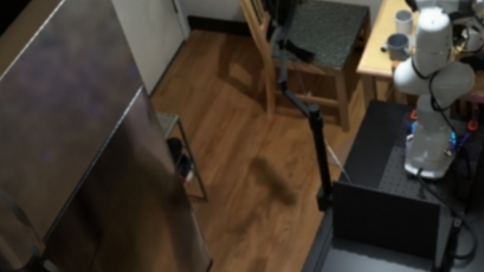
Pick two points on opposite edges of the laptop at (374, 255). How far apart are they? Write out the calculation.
Actual span ≈ 32.8 cm
Edges: (329, 246), (432, 268)
Apparent span = √((432 - 329)² + (268 - 246)²) = 105 px
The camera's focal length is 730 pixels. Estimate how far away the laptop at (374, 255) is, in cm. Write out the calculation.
Distance from the camera = focal length · actual span / apparent span = 730 · 32.8 / 105 = 228.0 cm
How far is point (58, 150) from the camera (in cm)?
201.7
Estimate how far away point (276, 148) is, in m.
3.775
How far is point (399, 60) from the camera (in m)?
2.965
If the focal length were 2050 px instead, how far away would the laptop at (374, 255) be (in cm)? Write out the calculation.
Distance from the camera = focal length · actual span / apparent span = 2050 · 32.8 / 105 = 640.4 cm
